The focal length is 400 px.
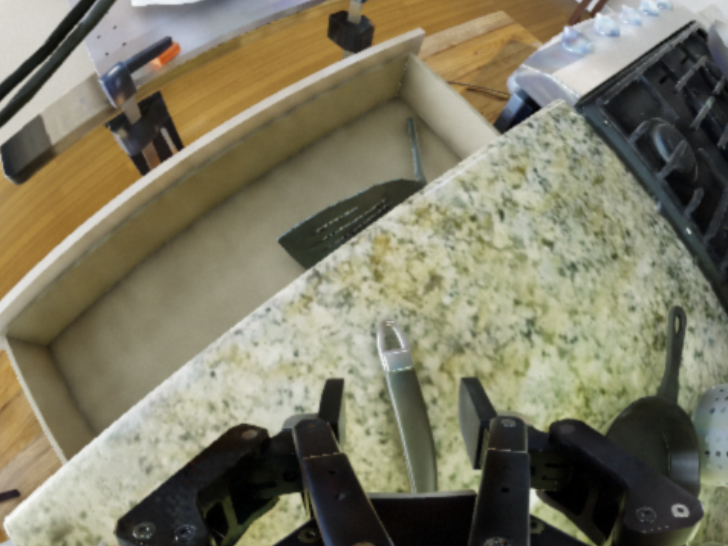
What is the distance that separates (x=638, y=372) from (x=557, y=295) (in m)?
0.12

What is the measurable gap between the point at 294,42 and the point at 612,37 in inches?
56.64

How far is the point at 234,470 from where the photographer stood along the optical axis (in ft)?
0.32

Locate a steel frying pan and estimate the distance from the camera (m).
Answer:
(719, 42), 0.480 m

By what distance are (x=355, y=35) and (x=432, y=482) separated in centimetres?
54.8

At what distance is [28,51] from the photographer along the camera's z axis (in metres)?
0.39

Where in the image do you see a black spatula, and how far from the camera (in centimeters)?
[418, 433], 27.2 centimeters

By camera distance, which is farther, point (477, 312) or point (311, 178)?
point (311, 178)

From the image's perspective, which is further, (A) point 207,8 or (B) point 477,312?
(A) point 207,8

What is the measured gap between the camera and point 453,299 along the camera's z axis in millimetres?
325

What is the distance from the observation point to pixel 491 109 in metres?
1.58

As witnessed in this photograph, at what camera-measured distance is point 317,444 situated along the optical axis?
0.11 m

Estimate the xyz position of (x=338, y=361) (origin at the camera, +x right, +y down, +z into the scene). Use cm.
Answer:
(-1.9, 6.7, 29.9)

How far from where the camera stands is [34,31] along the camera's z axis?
15.73 inches

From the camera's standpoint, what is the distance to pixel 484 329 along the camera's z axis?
32.0 cm

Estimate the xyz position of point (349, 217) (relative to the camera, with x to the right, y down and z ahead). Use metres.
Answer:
(-0.017, -0.063, 0.459)

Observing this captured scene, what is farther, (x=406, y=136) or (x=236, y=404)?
(x=406, y=136)

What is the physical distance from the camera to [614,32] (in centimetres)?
47.9

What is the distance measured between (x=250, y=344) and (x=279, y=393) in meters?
0.04
